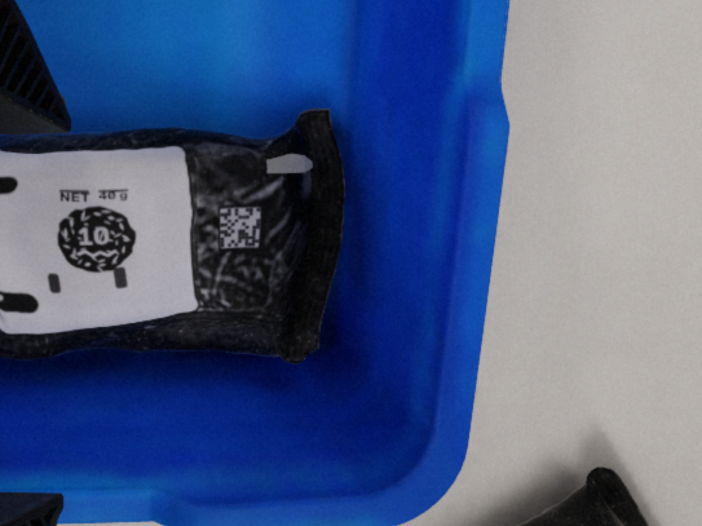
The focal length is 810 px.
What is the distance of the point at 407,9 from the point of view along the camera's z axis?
23.2 centimetres

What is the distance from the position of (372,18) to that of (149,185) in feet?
0.29

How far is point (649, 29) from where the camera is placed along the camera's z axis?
29.0cm

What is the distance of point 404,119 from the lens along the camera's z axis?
23.7cm

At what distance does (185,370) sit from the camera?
0.898ft

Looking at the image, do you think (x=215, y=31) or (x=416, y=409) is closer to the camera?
(x=416, y=409)

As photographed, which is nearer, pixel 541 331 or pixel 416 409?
pixel 416 409

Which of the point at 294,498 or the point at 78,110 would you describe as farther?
the point at 78,110

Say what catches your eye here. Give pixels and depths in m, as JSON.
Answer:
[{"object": "black packet", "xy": [70, 281], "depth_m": 0.235}]

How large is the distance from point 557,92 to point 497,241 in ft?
0.19

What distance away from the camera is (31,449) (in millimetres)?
227

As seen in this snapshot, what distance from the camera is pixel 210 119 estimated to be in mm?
268

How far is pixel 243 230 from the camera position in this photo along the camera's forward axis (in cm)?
24.3

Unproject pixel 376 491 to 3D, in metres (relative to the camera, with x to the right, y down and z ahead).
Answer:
(0.007, 0.063, 0.223)

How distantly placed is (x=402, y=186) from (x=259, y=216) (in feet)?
0.14

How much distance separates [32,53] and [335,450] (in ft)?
0.45

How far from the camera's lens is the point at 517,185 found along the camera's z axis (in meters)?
0.29

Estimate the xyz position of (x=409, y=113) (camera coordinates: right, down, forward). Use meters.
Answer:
(0.017, -0.043, 0.235)
